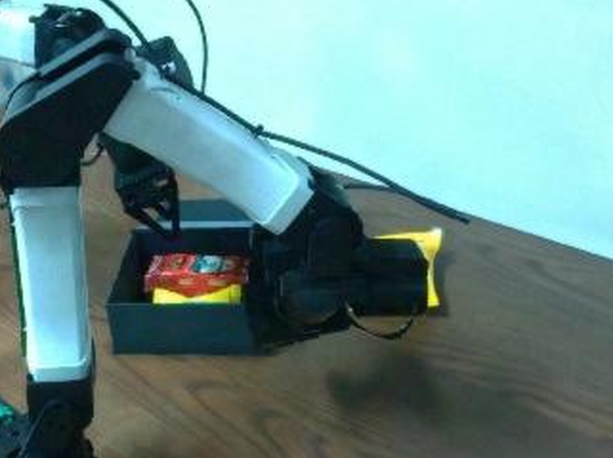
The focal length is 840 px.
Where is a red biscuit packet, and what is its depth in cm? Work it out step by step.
Pixel: (211, 279)
Opposite edges: (145, 278), (255, 270)
Size in the image = √((255 − 145)² + (278 − 270)²) = 110 px
True size ≈ 15.0 cm
Distance from the camera = focal length × true size ÷ size in the image = 840 × 15.0 ÷ 110 = 114.5 cm
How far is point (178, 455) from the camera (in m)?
0.918
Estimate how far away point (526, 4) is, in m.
1.166
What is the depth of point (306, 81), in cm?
151.4
